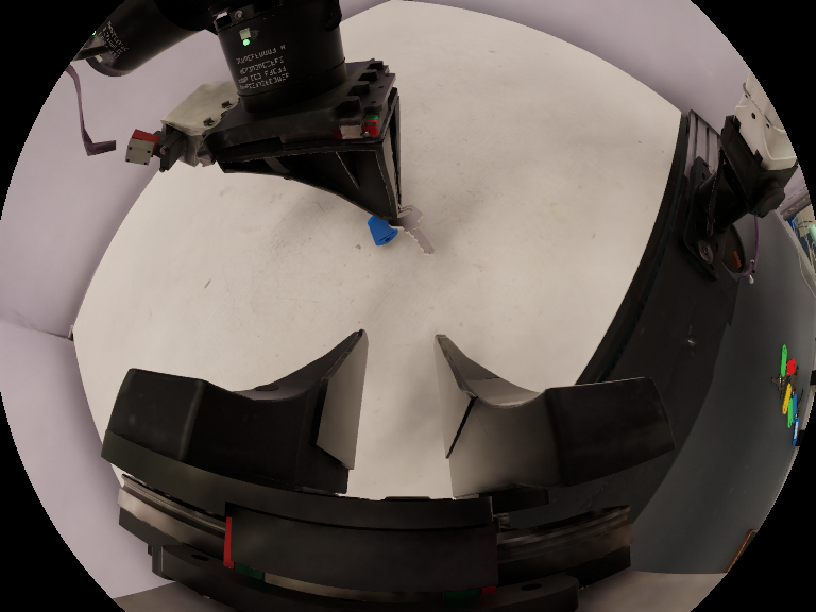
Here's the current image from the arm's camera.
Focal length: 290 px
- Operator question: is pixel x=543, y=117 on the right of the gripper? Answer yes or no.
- yes
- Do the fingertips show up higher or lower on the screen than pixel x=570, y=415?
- In the image, the fingertips appear higher than pixel x=570, y=415.
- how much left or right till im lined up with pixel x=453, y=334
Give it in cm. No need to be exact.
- It comes to 4 cm to the right.
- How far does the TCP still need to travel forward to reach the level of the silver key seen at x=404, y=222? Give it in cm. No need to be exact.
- Looks like 9 cm.
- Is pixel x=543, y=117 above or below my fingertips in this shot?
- Pixel x=543, y=117 appears above the fingertips in the shot.
